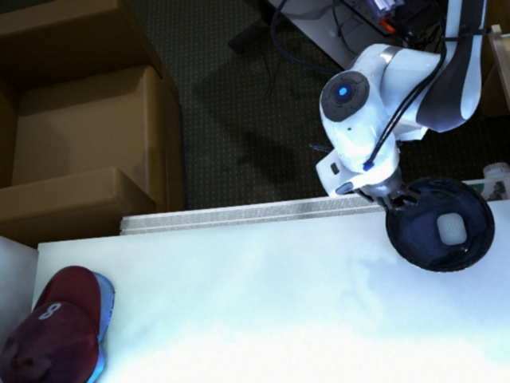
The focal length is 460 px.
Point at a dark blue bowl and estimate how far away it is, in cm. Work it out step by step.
Location: (426, 250)
Edge pixels: (410, 264), (471, 187)
Size in the image = √((471 - 410)² + (264 - 187)²) = 98 px
Physical size ≈ 18.9 cm
Distance = focal length × physical size / size in the image = 460 × 18.9 / 98 = 88.7 cm
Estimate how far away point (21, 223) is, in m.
1.25
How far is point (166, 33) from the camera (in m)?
2.29
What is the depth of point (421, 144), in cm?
182.4
